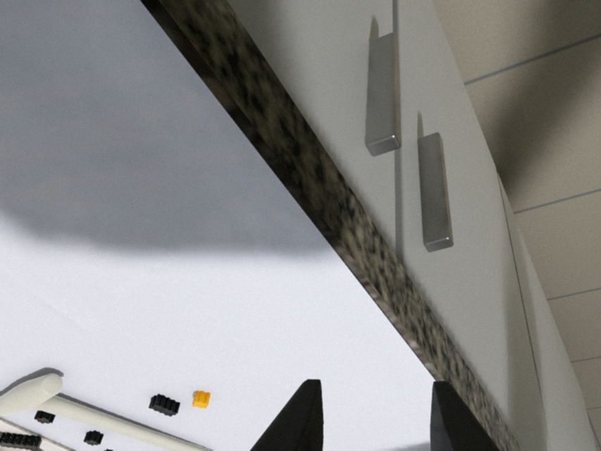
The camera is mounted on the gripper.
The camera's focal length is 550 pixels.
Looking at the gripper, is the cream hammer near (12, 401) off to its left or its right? Left
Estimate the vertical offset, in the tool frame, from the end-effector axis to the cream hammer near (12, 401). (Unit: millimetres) Down: 109 mm
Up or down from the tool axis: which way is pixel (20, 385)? Down
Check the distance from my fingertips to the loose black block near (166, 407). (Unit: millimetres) 195 mm
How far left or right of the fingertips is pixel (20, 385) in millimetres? Left: 165 mm
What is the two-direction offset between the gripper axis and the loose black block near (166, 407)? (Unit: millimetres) Left: 101 mm, then down: 121 mm
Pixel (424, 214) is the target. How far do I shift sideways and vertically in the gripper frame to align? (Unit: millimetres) Right: 35 mm, then down: 103 mm
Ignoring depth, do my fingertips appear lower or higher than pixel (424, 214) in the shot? Lower
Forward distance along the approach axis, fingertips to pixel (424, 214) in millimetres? 293 mm
